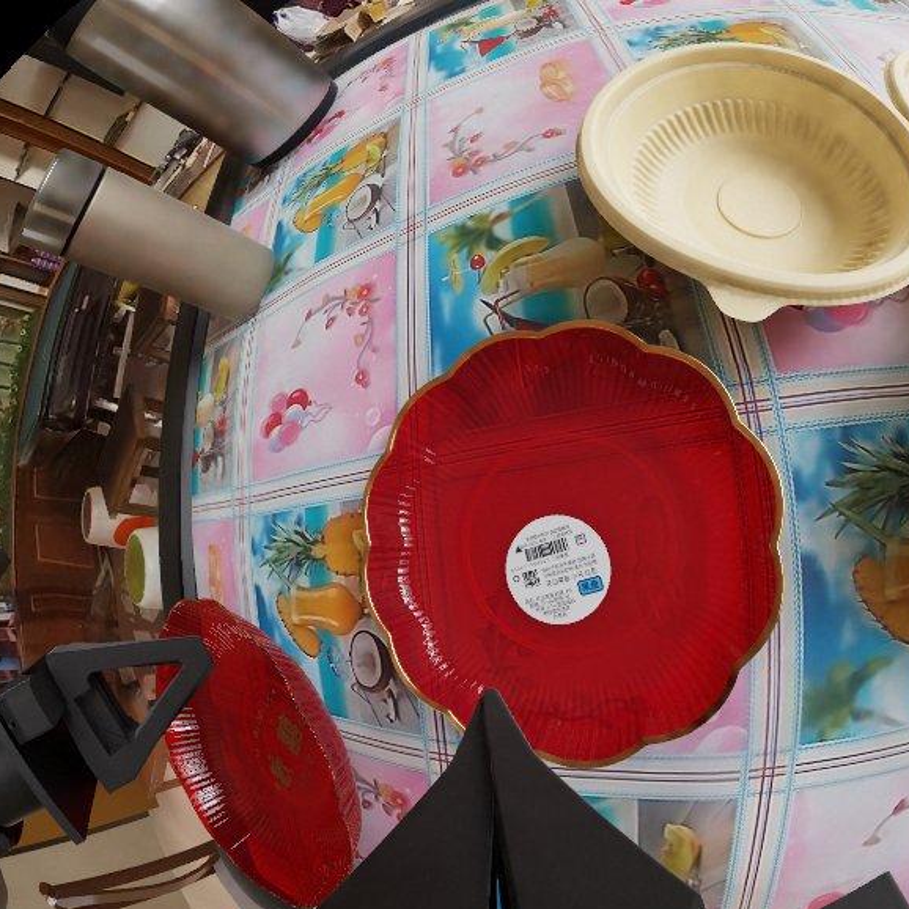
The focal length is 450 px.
jaw tips to the red plate at [603, 595] forward along the tool axis - 6.5 cm
side offset from the gripper to the red plate at [603, 595] - right: 4.6 cm
the cream bowl at [710, 189] L/R of the jaws - right
range to the thermos bottle at [220, 283] - 25.3 cm
the point at [66, 691] lateral side vs the fingertips - left
